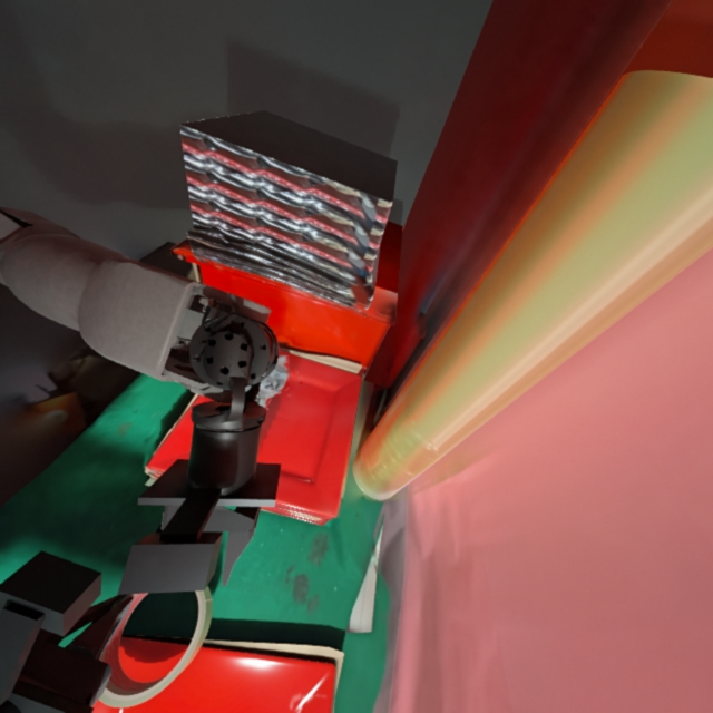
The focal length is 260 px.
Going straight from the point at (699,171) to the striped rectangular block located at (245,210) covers 36.2 cm.
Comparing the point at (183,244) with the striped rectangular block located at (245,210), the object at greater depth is the point at (183,244).
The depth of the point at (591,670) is 17.2 cm.
